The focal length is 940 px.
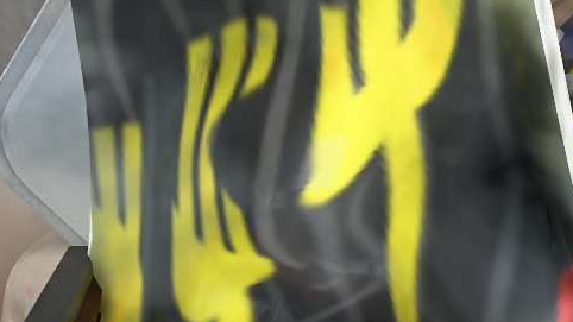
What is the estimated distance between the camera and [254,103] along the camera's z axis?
0.10 m

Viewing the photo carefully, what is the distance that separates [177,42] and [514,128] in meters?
0.04

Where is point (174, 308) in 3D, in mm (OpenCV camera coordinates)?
(-13, 17, 110)

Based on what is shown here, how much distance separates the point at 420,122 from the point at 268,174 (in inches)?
0.80

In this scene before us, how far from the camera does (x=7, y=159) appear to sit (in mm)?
318

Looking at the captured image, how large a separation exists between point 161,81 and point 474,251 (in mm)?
43

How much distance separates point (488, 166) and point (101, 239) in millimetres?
50

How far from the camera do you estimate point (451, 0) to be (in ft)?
0.34

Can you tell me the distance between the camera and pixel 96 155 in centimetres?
12.2

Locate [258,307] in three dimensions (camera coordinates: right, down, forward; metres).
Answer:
(-0.003, 0.017, 0.111)

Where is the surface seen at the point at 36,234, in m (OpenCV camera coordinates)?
(-0.142, 0.042, 0.550)

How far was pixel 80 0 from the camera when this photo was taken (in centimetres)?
11.5

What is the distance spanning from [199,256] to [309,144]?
20 millimetres

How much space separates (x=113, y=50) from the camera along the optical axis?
0.384 feet

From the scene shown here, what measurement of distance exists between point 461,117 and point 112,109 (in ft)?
0.14

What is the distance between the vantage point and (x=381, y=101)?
10.3cm

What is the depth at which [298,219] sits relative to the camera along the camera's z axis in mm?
100

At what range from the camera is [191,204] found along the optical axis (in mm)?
108
